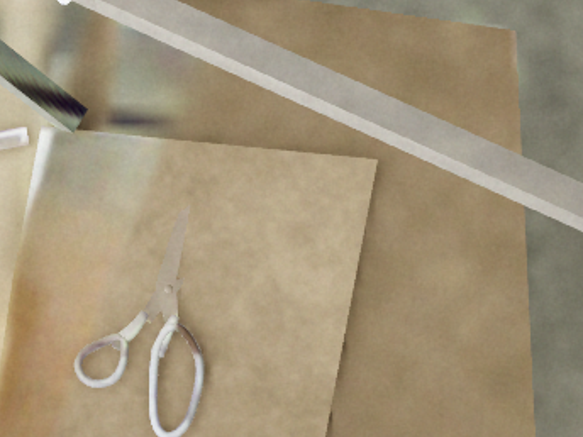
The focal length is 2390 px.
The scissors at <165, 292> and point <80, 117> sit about 0.15 meters from each other.
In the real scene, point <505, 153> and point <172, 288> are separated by 0.36 meters, point to point.
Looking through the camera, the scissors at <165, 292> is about 1.83 meters away.
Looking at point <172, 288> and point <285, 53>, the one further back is point <172, 288>.
